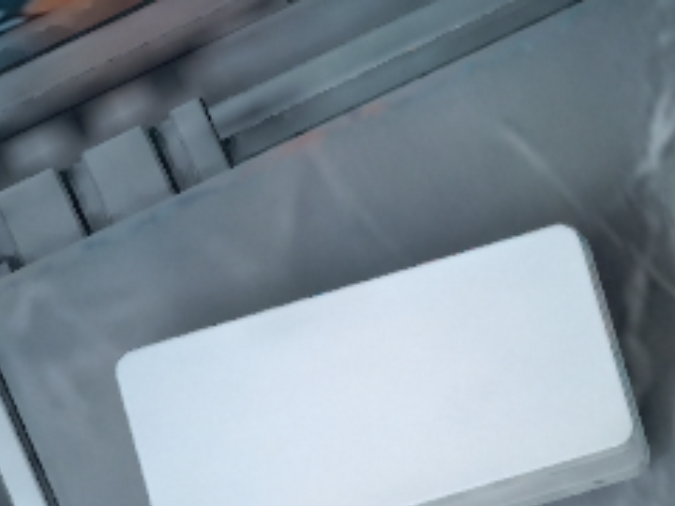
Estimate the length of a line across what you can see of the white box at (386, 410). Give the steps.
Real size ≈ 14.0 cm
Edges: (146, 481), (618, 343)
Size in the image = √((618 - 146)² + (481 - 343)²) = 492 px
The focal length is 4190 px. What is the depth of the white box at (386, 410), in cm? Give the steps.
Distance = focal length × real size / size in the image = 4190 × 14.0 / 492 = 119.2 cm
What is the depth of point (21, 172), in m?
1.310
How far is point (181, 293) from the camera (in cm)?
125.9
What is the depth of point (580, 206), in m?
1.247
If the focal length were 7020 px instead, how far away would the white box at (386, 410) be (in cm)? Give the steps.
Distance = focal length × real size / size in the image = 7020 × 14.0 / 492 = 199.8 cm
